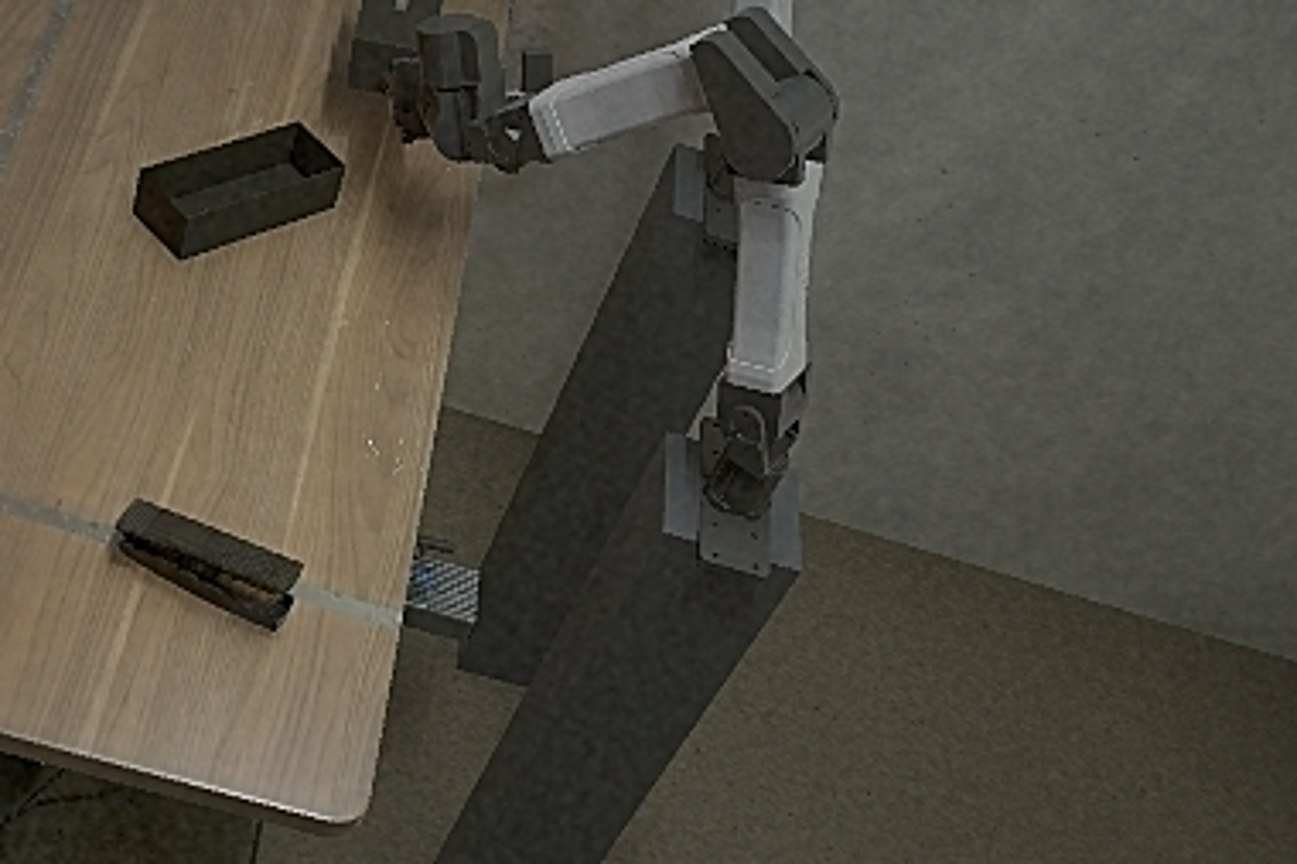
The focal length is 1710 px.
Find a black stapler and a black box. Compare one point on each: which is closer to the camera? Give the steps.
Black stapler: at (257, 585), depth ~ 136.2 cm
Black box: at (244, 172), depth ~ 173.9 cm
Compare the depths: 136.2 < 173.9
Answer: black stapler
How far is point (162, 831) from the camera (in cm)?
228.1
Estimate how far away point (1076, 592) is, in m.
3.077
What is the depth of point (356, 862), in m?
2.335
